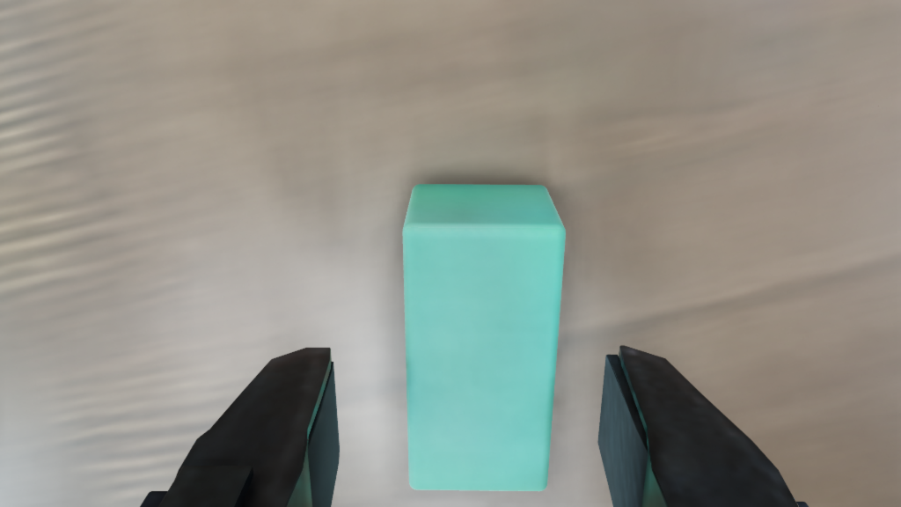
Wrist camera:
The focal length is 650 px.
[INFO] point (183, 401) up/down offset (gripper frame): down 2.3 cm
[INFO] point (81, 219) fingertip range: 10.0 cm
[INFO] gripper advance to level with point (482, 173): 3.4 cm
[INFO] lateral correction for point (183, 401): left
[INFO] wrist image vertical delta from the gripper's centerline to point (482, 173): up 3.8 cm
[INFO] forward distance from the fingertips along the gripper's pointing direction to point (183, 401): 3.6 cm
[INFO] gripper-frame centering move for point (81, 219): left 8.9 cm and up 2.7 cm
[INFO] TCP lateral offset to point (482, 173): right 0.3 cm
